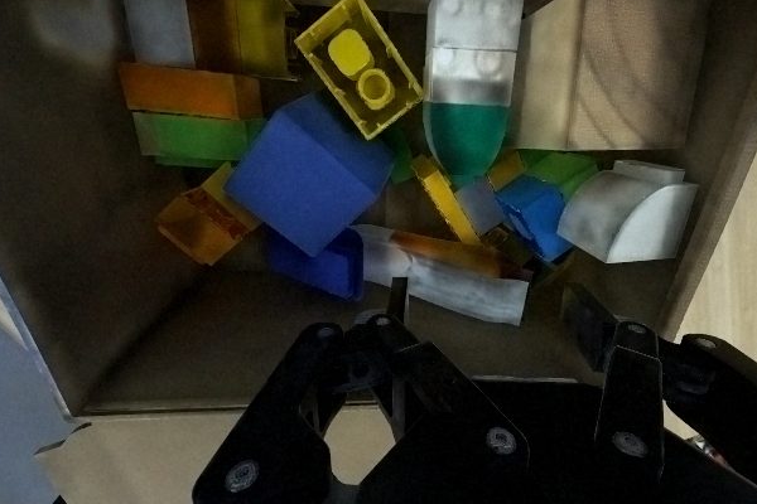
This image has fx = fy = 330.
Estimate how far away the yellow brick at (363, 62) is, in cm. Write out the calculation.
Actual span ≈ 3.1 cm
Opposite edges: (329, 88), (391, 42)
Apparent span = sqrt((391 - 329)^2 + (88 - 42)^2) = 77 px
Depth = focal length * actual span / apparent span = 330 * 3.1 / 77 = 13.3 cm
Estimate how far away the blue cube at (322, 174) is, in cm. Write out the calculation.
Actual span ≈ 5.1 cm
Opposite edges: (263, 129), (366, 208)
Apparent span = sqrt((366 - 263)^2 + (208 - 129)^2) = 130 px
Depth = focal length * actual span / apparent span = 330 * 5.1 / 130 = 12.9 cm
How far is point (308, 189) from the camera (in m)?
0.142
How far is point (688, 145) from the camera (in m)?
0.125
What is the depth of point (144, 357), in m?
0.146
